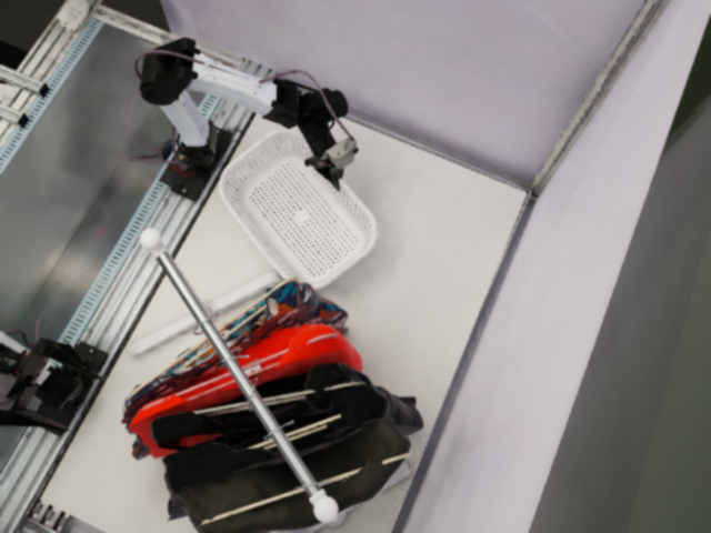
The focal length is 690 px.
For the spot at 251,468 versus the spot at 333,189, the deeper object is the spot at 333,189.
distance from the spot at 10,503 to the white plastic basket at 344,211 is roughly 3.1 feet
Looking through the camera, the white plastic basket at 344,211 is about 5.4 feet away.
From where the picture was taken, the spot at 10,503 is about 4.8 feet away.
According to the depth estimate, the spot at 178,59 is 4.3 feet from the camera.
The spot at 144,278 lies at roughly 5.3 feet from the camera.
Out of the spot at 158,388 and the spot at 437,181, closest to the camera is the spot at 158,388.
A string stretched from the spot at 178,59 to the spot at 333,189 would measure 1.6 feet.
